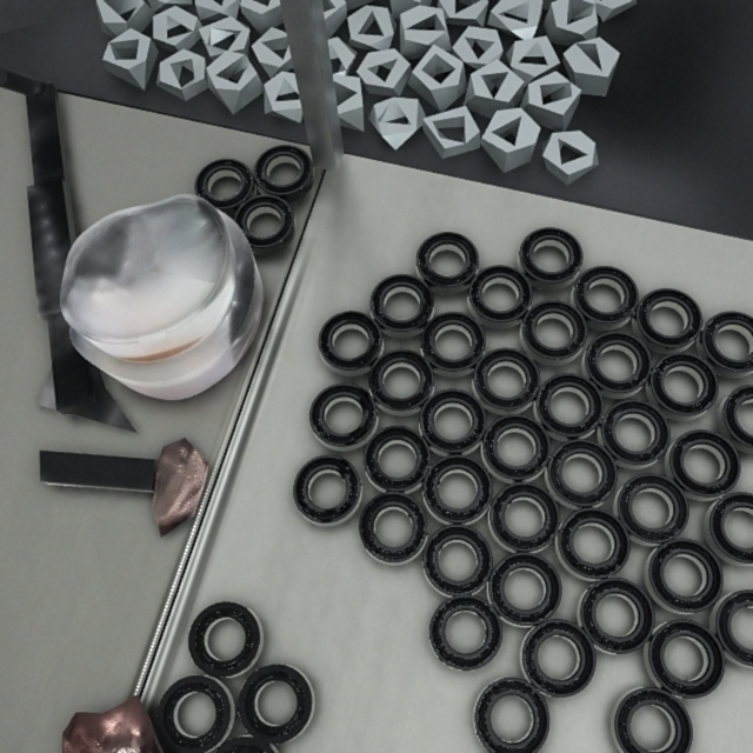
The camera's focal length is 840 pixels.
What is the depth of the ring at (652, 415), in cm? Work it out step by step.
Real span: about 7.2 cm
Opposite edges: (611, 406), (657, 459)
Span in the image = sqrt((657 - 611)^2 + (459 - 406)^2) = 70 px
Depth = focal length * real span / span in the image = 840 * 7.2 / 70 = 86.4 cm
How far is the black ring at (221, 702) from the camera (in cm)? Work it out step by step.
Real span: about 7.6 cm
Opposite edges: (156, 714), (235, 714)
Span in the image = 235 - 156 = 79 px
Depth = focal length * real span / span in the image = 840 * 7.6 / 79 = 80.8 cm
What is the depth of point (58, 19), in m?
1.181
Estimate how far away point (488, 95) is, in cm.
106.0
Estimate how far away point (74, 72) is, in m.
1.148
